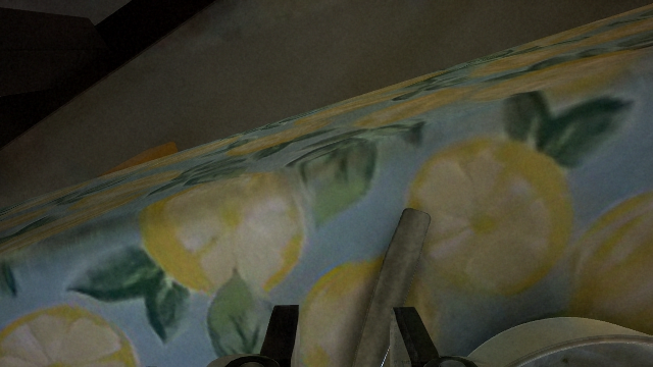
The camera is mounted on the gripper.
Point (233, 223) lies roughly 127 mm from the fingertips.
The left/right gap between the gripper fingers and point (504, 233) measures 79 mm right.
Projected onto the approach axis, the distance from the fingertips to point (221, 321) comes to 121 mm.
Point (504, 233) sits 281 mm from the camera.
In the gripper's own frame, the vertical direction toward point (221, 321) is down.
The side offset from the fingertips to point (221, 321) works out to 56 mm left.
